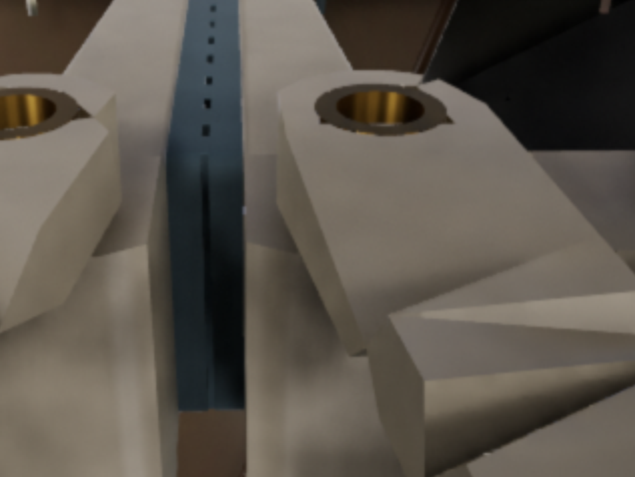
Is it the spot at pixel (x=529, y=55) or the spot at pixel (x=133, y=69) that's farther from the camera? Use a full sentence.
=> Of the spot at pixel (x=529, y=55) and the spot at pixel (x=133, y=69), the one sitting further away is the spot at pixel (x=529, y=55).
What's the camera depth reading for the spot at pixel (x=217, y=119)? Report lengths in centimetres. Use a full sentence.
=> Relative to the camera, the spot at pixel (x=217, y=119) sits at a depth of 5.5 centimetres.
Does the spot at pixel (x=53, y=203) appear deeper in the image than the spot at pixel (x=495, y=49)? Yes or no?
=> No.
